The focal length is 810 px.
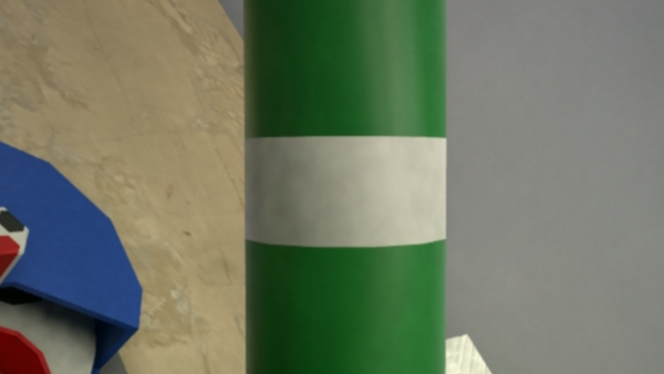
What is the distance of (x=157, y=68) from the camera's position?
2.188 feet

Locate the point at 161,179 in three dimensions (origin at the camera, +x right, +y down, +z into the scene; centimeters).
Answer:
(-12.2, -0.5, 58.1)

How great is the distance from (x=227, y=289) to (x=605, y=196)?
0.28 metres

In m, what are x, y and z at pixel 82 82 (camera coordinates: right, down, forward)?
(-0.181, -0.076, 0.593)

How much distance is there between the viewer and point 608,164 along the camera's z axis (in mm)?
581

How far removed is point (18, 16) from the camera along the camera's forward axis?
59.4cm

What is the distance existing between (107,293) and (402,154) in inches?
11.80

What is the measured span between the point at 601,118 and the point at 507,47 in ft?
0.31

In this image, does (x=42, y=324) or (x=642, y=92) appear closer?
(x=42, y=324)

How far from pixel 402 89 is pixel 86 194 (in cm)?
41.4

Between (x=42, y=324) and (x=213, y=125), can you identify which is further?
(x=213, y=125)

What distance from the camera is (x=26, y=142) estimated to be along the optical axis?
520 mm

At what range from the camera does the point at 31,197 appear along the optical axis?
0.42 m

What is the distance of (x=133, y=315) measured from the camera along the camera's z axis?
1.365ft

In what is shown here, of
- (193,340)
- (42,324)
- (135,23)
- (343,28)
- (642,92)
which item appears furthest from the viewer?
(135,23)

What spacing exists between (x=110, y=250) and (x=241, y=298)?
0.466ft

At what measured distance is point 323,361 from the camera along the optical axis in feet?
0.49

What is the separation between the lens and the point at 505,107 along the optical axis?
2.064 feet

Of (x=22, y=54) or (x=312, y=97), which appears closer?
(x=312, y=97)

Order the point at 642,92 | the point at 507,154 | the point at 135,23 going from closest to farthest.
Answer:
the point at 642,92 < the point at 507,154 < the point at 135,23

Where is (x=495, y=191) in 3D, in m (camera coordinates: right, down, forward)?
(0.128, 0.004, 0.636)

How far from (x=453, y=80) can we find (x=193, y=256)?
25.6cm

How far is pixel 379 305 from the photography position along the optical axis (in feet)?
0.49
